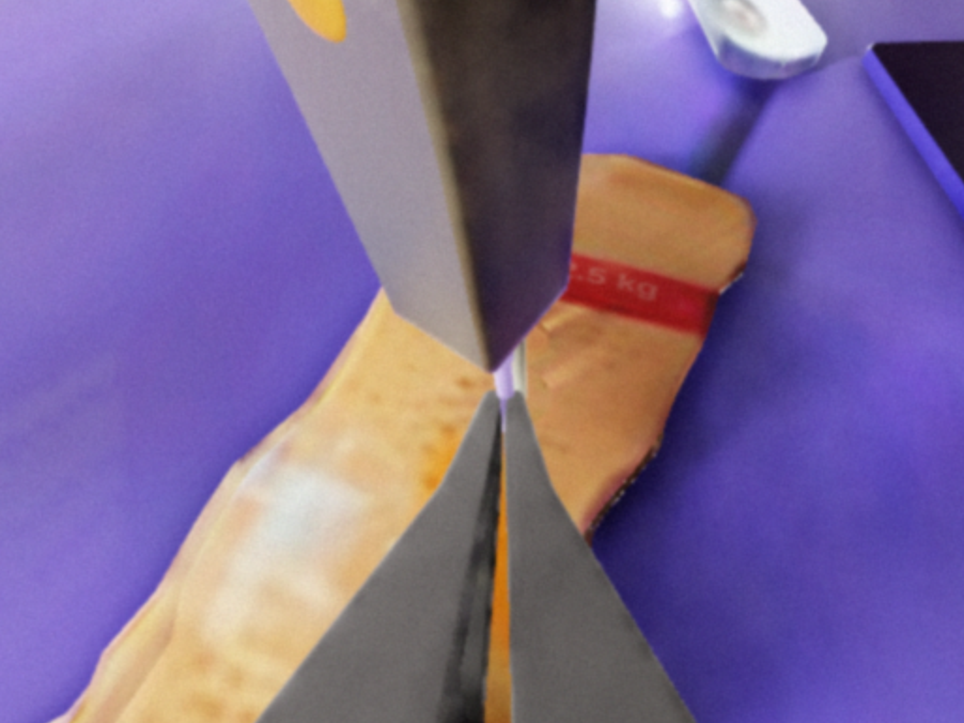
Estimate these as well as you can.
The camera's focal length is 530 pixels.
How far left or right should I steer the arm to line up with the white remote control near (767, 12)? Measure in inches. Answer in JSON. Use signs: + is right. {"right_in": 5.2}
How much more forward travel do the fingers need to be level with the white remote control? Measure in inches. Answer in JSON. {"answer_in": 9.4}
